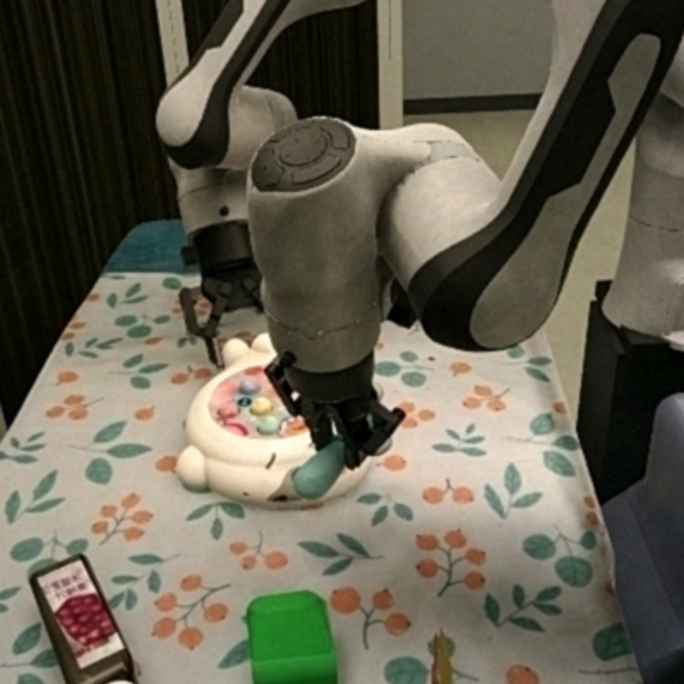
How far is the green toy block near <282, 666> from me, looking through this camera? A rough figure will do. Around 69 centimeters.
Check whether the distance from the camera to the light blue toy hammer near <311, 486> is below 40 centimeters. True or false? False
how far away is the dark brown bottle near <105, 652> from the camera in this shot
A rough figure will do. The dark brown bottle near <105, 652> sits about 69 centimeters away.
Range to the surface at <254, 352>? A rough figure will do. The depth is 107 centimeters.
Which would the camera see as farther away: the surface at <43, 86> or the surface at <47, 554>? the surface at <43, 86>
